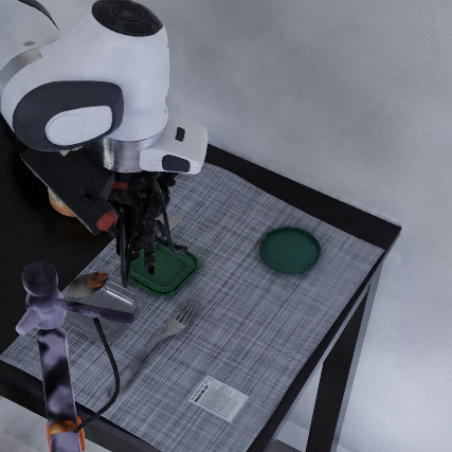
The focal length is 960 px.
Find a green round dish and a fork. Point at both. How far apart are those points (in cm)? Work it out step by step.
Green round dish: pixel (277, 245), depth ≈ 137.9 cm
Fork: pixel (177, 326), depth ≈ 126.6 cm
Offset in the image plane ≈ 16.9 cm
Depth offset = 137.9 - 126.6 = 11.3 cm
Total distance = √(offset in the image plane² + depth offset²) = √(16.9² + 11.3²) = 20.3 cm
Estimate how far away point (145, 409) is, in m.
1.186
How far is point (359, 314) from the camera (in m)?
1.529
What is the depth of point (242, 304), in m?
1.308
